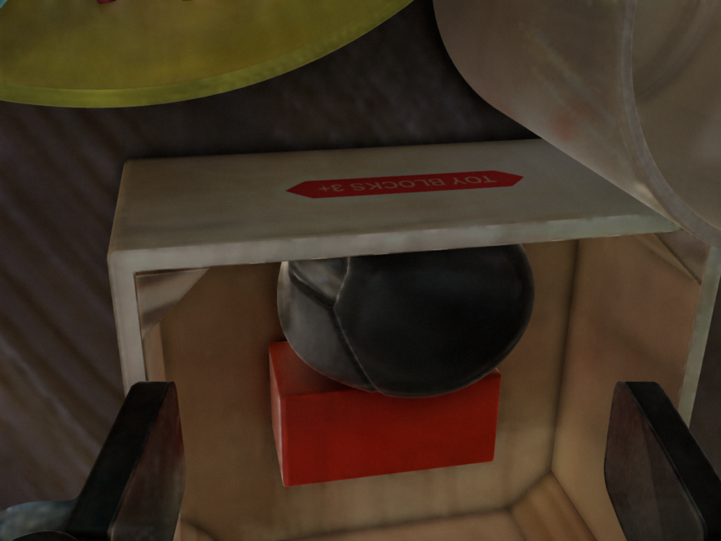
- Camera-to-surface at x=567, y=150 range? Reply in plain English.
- Its depth is about 15.9 cm.
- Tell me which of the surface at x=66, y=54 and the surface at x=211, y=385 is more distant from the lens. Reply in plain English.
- The surface at x=211, y=385 is further away.
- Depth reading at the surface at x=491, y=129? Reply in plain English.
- About 22.4 cm from the camera.
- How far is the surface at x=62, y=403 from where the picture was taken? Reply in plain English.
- It's 23.1 cm away.
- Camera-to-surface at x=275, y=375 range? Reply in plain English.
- Around 21.7 cm.
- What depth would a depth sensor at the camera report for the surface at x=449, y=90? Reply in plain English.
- Roughly 21.7 cm.
